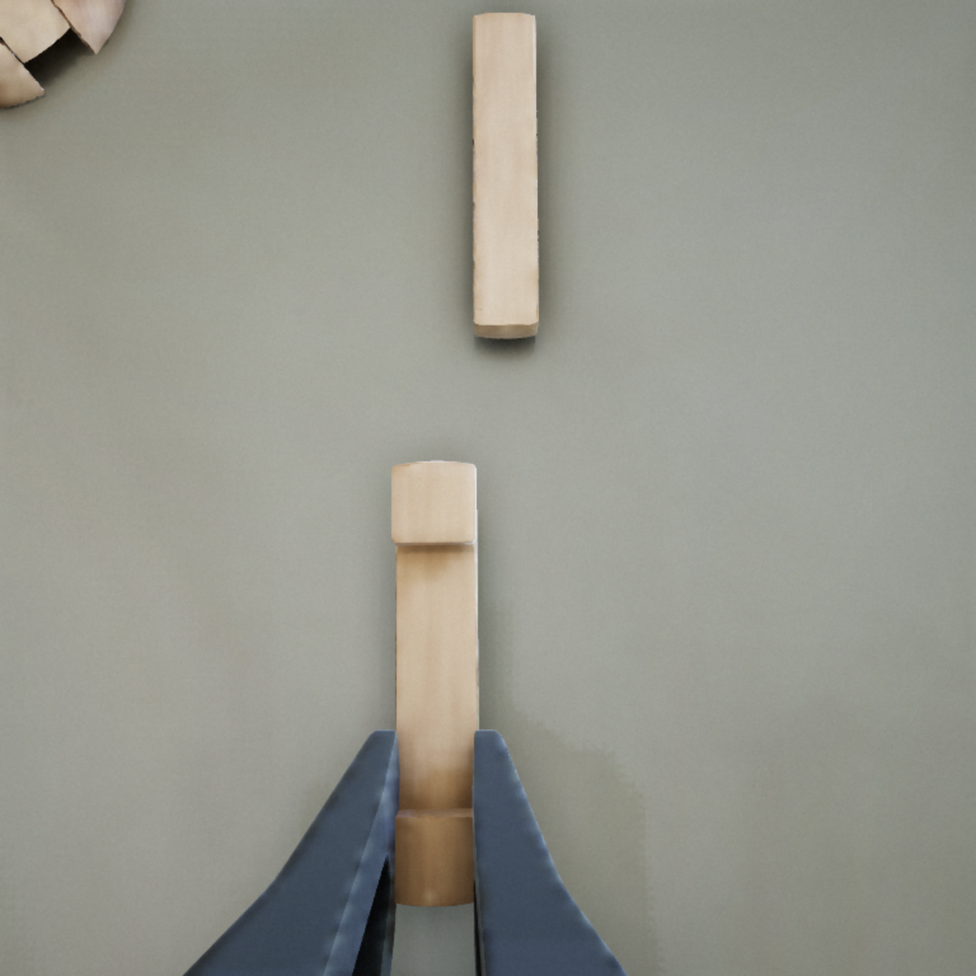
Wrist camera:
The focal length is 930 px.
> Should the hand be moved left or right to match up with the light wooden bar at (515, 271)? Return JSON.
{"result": "right"}
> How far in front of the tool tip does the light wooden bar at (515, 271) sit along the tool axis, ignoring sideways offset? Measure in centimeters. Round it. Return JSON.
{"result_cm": 7}
